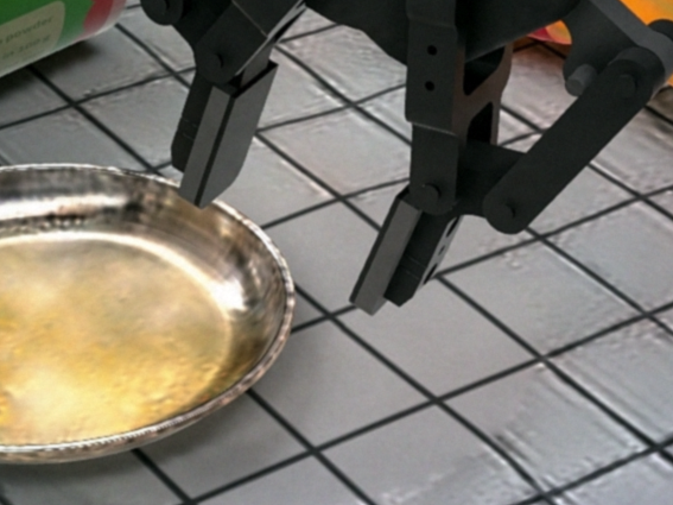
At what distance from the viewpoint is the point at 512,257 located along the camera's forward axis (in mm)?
709

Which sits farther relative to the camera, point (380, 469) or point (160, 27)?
point (160, 27)

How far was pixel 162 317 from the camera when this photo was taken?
0.679 m

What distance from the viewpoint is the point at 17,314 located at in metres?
0.679

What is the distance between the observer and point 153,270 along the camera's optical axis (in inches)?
27.50

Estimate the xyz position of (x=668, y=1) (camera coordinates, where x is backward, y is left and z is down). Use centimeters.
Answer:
(-76.4, -10.6, -8.0)

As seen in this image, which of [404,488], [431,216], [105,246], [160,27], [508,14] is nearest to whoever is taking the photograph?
[508,14]

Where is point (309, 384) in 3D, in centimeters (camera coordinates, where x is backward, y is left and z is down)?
(-65.5, 0.7, 3.6)

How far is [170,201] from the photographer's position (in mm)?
712

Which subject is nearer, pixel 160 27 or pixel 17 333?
pixel 17 333

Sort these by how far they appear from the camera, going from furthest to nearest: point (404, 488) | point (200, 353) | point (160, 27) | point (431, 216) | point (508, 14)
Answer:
point (160, 27) > point (200, 353) > point (404, 488) > point (431, 216) > point (508, 14)

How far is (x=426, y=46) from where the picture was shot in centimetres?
53.8

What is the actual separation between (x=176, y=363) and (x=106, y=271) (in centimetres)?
5.0

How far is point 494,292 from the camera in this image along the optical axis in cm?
69.3

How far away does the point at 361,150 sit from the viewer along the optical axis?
75.6 centimetres

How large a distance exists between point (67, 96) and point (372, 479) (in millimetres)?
218

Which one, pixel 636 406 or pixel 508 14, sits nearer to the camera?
pixel 508 14

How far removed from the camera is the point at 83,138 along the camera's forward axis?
0.761 meters

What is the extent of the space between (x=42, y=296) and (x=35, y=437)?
65mm

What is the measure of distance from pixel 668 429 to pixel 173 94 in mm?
225

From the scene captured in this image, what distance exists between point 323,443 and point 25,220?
5.34 inches

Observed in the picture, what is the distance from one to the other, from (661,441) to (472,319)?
73 millimetres

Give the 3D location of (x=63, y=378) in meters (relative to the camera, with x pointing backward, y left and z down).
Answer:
(-0.654, 0.075, 0.034)
